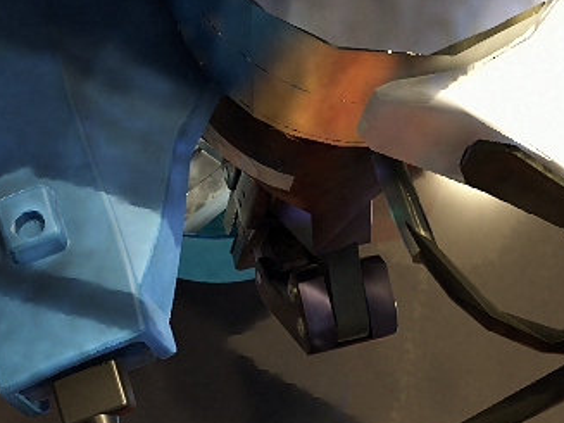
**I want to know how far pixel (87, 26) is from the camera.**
0.336m.

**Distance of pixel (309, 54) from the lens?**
0.302m.

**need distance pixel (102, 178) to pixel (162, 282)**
0.025m.

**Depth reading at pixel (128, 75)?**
0.335m.

